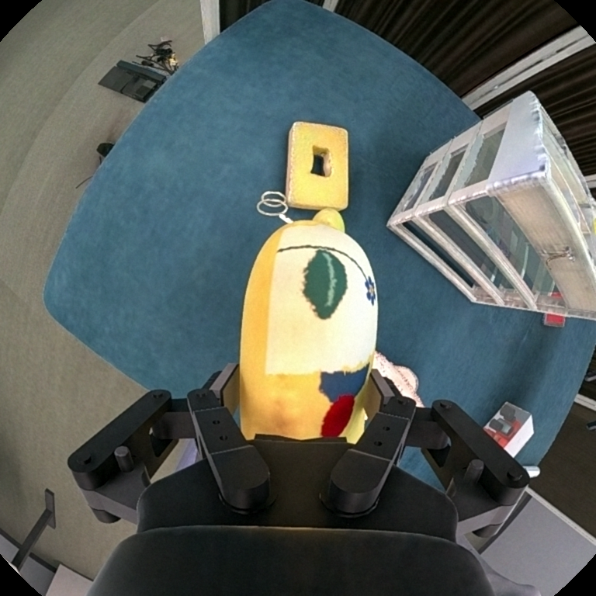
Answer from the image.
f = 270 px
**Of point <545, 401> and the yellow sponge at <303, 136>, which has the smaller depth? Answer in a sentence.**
Measured from the camera, the closer of point <545, 401> and the yellow sponge at <303, 136> is the yellow sponge at <303, 136>.

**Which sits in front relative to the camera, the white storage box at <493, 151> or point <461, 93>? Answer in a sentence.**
Between the white storage box at <493, 151> and point <461, 93>, the one closer to the camera is the white storage box at <493, 151>.

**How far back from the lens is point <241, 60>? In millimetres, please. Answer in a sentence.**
From the lens, point <241, 60> is about 285 millimeters away.

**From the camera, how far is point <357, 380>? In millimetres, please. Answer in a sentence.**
Point <357, 380> lies at roughly 122 millimeters from the camera.

